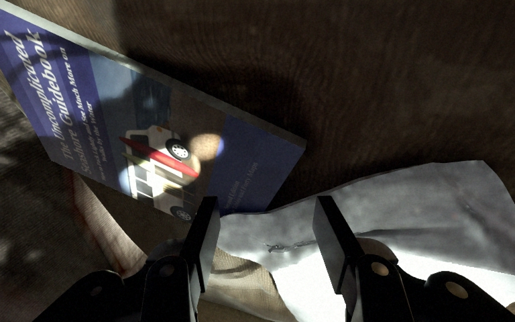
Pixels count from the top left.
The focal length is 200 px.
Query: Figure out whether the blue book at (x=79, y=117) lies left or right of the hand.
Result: left
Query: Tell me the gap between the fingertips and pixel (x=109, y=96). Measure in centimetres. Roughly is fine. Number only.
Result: 13
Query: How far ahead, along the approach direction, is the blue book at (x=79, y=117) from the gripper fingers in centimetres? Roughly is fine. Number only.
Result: 7
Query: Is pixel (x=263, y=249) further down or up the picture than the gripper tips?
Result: down
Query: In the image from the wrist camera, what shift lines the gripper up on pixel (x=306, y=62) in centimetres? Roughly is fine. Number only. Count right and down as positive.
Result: 2, -7
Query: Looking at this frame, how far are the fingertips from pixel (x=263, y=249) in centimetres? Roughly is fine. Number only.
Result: 9
